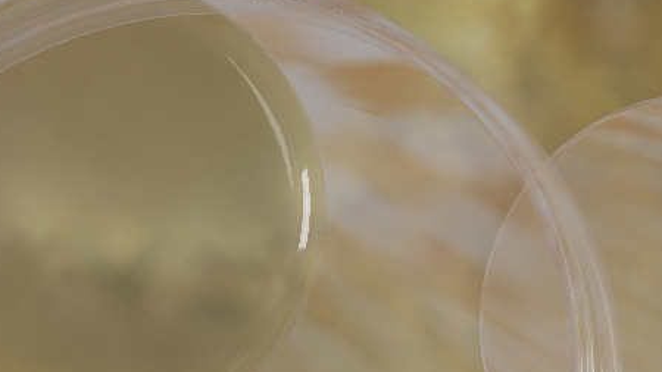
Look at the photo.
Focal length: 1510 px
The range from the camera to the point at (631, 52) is 28 cm.
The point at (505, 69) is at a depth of 27 cm.
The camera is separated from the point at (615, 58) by 28 cm.
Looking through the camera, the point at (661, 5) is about 28 cm away.
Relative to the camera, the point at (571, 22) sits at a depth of 27 cm.
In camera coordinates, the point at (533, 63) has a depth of 27 cm.
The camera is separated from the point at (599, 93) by 28 cm.
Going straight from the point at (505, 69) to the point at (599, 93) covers 2 cm.
